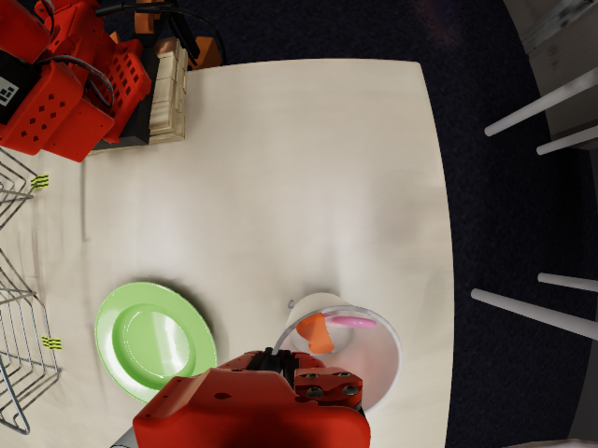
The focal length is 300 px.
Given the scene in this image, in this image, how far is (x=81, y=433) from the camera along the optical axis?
238 mm

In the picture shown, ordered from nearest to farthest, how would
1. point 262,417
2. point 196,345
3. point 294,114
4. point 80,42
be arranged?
1. point 262,417
2. point 80,42
3. point 196,345
4. point 294,114

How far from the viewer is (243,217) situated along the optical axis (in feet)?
0.83

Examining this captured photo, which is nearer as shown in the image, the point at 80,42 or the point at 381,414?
the point at 80,42

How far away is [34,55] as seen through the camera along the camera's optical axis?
83 mm

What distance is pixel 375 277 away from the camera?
0.26m

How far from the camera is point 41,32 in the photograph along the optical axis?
7.8cm

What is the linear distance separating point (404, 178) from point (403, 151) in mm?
26

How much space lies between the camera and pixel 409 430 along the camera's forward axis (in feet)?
0.82

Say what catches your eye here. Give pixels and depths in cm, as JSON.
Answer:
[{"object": "pink fork", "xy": [334, 318], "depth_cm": 14.0}, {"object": "orange knife", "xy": [314, 333], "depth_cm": 15.2}, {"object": "metal dish rack", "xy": [22, 398], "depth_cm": 15.9}]

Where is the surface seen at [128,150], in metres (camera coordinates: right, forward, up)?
(-0.164, 0.251, 0.071)

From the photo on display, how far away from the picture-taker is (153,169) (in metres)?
0.25

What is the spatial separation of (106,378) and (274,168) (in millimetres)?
281

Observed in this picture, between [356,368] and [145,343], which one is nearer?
[356,368]

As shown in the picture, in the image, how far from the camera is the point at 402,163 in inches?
10.19

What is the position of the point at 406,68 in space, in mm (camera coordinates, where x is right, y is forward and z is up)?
(109, 262, 158)

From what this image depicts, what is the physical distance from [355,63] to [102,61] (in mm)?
227

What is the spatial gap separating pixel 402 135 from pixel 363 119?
40 millimetres
